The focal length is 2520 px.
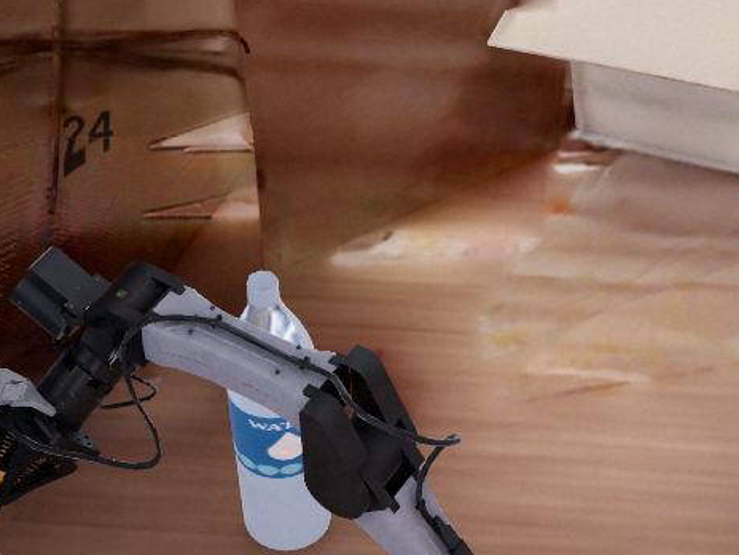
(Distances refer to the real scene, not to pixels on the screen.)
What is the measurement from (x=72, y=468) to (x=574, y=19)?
0.720m

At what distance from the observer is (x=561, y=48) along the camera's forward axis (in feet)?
8.545

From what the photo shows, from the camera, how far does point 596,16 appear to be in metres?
2.633

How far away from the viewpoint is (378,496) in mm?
2196

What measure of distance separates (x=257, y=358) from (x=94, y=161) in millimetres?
474

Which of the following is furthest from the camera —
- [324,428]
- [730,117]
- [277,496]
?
[730,117]

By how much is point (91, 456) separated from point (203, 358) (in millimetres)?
146

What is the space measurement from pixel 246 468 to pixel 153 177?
330mm

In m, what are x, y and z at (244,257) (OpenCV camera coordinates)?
(-0.135, -0.021, 2.724)

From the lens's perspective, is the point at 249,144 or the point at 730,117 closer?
the point at 249,144

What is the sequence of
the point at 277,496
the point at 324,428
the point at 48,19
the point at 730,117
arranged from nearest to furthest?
the point at 324,428
the point at 277,496
the point at 48,19
the point at 730,117

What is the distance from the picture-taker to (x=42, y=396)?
232.8 centimetres

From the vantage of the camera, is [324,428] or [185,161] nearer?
[324,428]

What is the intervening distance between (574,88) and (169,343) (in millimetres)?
881

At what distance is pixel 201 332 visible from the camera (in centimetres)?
222.3

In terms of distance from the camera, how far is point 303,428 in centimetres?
216.4

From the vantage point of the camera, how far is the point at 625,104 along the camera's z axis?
2948mm

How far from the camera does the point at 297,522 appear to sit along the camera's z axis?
2548 mm

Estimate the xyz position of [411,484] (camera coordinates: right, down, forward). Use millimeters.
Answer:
(37, 182, 2228)

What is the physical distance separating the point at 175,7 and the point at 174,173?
0.690 feet

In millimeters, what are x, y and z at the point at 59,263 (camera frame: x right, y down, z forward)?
(-284, -12, 2316)

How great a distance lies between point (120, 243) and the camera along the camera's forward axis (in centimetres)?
268.7

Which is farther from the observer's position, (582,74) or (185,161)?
(582,74)
